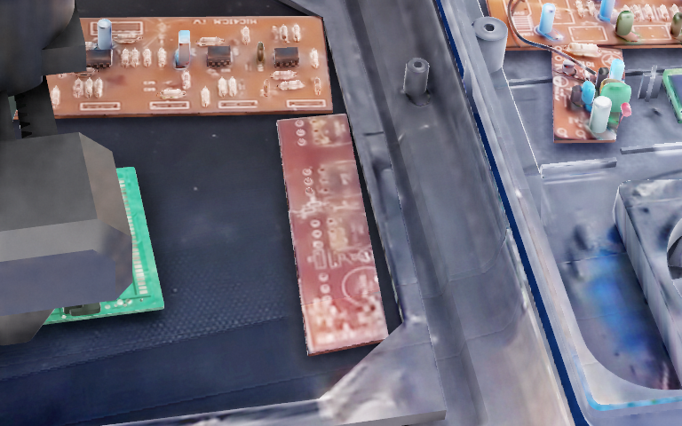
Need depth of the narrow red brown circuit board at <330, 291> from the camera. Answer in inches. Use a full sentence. The distance between the lens and the narrow red brown circuit board at <330, 291> is 25.0 inches.
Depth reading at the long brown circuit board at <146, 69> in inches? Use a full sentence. From the viewpoint of this photo, the long brown circuit board at <146, 69> is 27.7 inches away.
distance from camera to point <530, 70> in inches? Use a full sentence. Point <530, 70> appears at a camera distance of 28.4 inches.
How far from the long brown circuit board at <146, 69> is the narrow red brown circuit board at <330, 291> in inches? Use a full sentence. The estimated distance from the long brown circuit board at <146, 69> to the narrow red brown circuit board at <330, 291> is 4.9 inches.
